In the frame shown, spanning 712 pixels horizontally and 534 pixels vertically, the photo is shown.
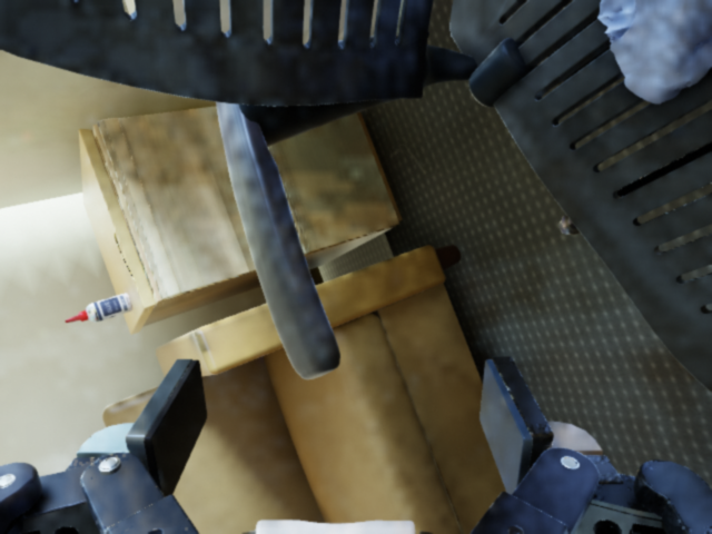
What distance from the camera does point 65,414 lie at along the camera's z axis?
141.9cm

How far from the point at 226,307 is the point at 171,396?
1634 millimetres

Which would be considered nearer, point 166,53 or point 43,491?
point 43,491

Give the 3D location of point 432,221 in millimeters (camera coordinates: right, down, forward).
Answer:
(202, -119, 1272)

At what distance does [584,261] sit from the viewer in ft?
3.090

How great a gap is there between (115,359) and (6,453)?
35.8 cm

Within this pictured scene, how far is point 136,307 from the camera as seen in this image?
42.94 inches

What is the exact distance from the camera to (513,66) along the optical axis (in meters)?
0.400

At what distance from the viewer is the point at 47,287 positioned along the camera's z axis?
4.809 ft

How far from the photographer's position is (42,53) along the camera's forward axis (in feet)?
0.837

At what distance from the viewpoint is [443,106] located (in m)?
1.122

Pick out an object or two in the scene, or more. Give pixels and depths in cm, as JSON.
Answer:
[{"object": "white bottle", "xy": [112, 306], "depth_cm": 111.5}, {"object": "black chair", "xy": [255, 94], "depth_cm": 31.0}]

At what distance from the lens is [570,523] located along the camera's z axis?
0.090 metres

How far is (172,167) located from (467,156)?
2.158 ft

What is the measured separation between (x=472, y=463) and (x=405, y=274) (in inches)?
17.75

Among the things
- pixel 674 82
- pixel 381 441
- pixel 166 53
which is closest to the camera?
pixel 166 53

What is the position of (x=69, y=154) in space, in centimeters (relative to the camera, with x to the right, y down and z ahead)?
(-77.3, -30.5, 129.6)

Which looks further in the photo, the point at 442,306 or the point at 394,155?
the point at 394,155
